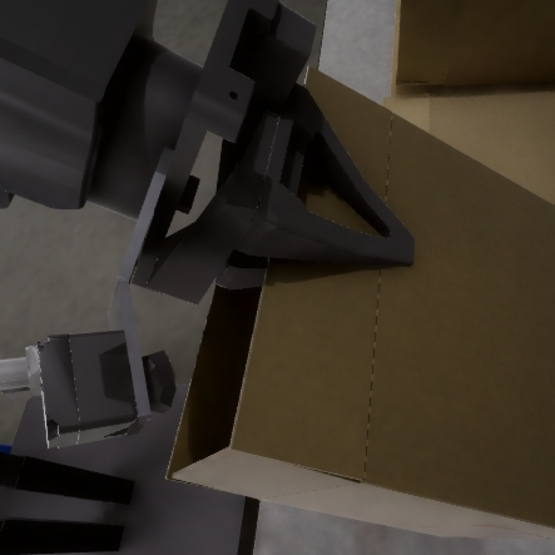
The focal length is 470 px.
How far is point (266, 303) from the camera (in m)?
0.16
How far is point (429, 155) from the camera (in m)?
0.23
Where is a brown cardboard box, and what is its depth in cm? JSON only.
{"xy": [371, 376], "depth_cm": 17.0}
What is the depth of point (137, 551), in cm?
100.5
